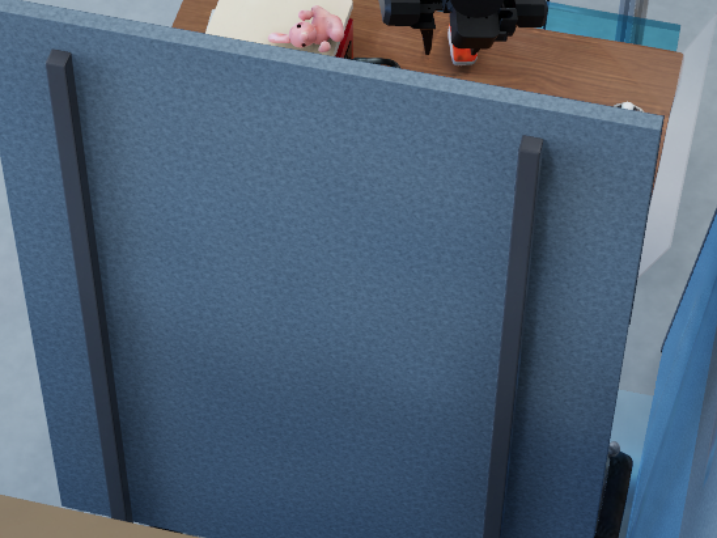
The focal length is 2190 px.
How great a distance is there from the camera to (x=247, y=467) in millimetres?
2741

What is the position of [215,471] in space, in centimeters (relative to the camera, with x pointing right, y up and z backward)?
(-18.1, -25.6, -276.6)

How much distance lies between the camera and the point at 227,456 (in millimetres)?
2732

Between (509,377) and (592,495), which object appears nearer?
(509,377)

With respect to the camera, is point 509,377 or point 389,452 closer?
point 509,377

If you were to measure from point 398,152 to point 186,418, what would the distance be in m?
0.609

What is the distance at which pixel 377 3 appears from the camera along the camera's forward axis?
2650mm

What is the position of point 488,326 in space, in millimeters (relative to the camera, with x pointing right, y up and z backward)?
(143, -63, -2406)

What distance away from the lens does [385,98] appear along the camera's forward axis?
2169mm

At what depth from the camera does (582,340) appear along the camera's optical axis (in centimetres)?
238.5

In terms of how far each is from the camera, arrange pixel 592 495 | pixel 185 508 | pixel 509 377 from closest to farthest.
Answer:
pixel 509 377
pixel 592 495
pixel 185 508

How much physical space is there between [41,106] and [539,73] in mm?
614

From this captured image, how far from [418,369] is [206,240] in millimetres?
291

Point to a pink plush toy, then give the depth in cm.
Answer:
[331, 26], 244.1 cm

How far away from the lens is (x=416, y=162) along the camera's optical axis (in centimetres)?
223.0

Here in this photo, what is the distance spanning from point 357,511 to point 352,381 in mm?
271

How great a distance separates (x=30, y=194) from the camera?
95.47 inches

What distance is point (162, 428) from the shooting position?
272.0 cm
